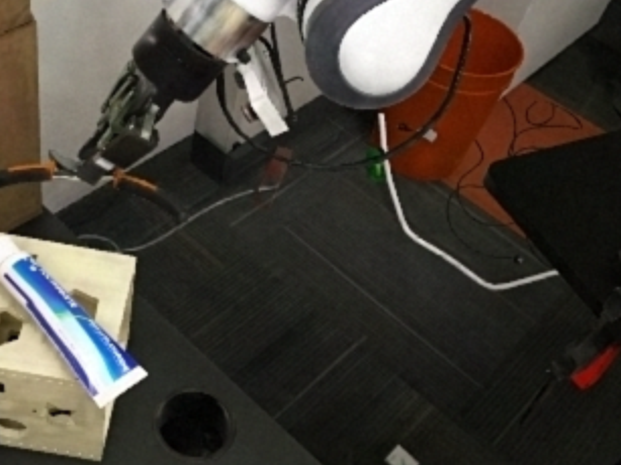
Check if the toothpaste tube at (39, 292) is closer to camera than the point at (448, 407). yes
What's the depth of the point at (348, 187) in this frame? 7.1 ft
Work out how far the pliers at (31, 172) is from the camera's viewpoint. 2.4 ft
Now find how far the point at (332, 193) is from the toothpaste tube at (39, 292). 5.0 ft
